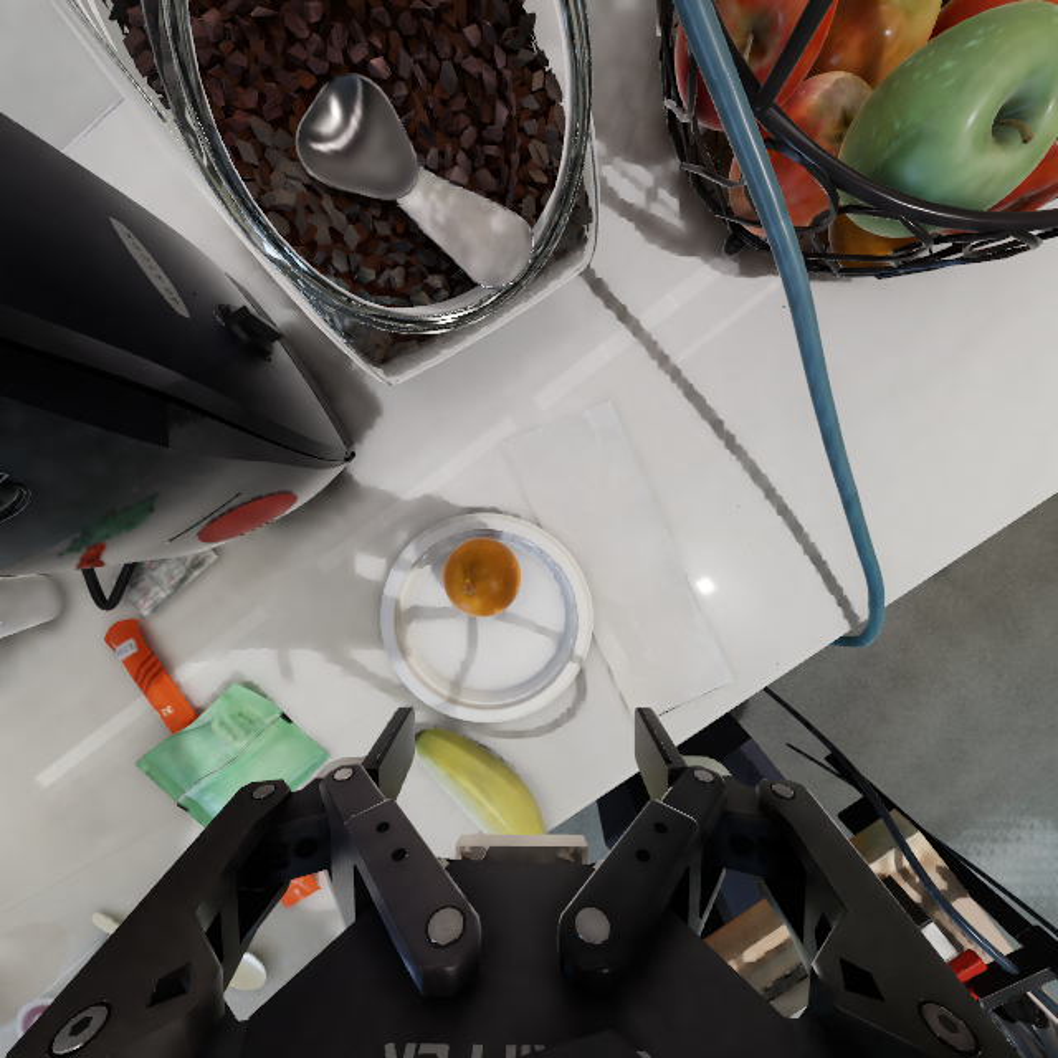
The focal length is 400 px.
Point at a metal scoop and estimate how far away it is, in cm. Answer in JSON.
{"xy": [346, 139], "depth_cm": 17.8}
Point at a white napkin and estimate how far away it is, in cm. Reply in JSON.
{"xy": [561, 458], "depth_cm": 28.3}
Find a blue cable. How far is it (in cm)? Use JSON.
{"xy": [746, 136], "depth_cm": 13.6}
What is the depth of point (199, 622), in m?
0.300
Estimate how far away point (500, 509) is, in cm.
28.9
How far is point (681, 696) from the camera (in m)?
0.301
